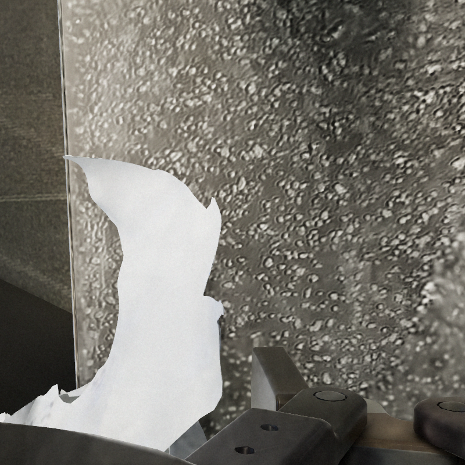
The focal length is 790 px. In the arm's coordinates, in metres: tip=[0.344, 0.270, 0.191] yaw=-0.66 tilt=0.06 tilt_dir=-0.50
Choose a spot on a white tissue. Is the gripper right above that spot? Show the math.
White tissue: at (146, 396)
Spot straight below the gripper: (112, 313)
Gap right in the image ≈ 0.009 m
Gap up in the image ≈ -0.011 m
Image right, in the arm's axes = (cos(yaw), sin(yaw)) = (cos(-0.66), sin(-0.66)) = (0.790, -0.613)
Image up, in the arm's axes = (-sin(yaw), cos(yaw)) = (0.613, 0.790)
Move = gap right · image right + gap up · image up = 0.009 · (0.790, -0.613) + (-0.011) · (0.613, 0.790) = (0.000, -0.014) m
New position = tip + move = (0.344, 0.270) + (0.000, -0.014) = (0.344, 0.256) m
Length of the move = √(0.000² + (-0.014)²) = 0.014 m
Lined up (within 0.02 m)? 0.014 < 0.02, so yes
